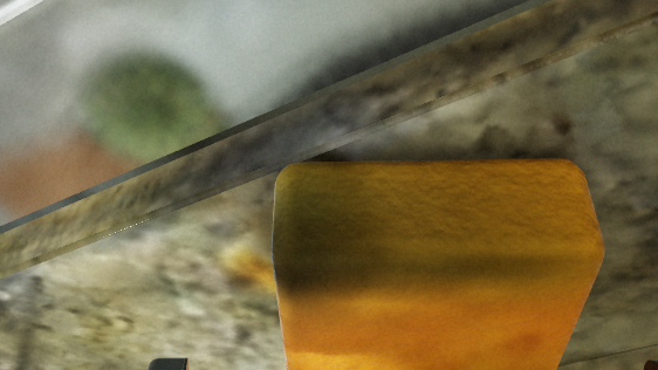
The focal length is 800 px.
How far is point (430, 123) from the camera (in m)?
0.178
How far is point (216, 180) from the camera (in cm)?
20.1
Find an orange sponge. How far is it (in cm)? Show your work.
Pixel: (494, 300)
Opposite edges: (275, 283), (595, 278)
Size in the image = sqrt((595 - 275)**2 + (283 - 278)**2) = 320 px
Real size ~ 7.0 cm
Depth = focal length * real size / size in the image = 800 * 7.0 / 320 = 17.5 cm
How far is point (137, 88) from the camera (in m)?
0.250
